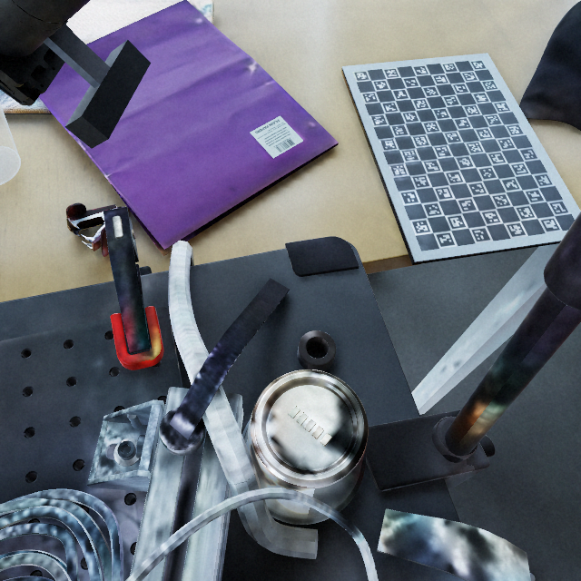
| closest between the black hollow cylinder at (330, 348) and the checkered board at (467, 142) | black hollow cylinder |
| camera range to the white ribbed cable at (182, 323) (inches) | 12.4 |
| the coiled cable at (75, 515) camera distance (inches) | 10.8 |
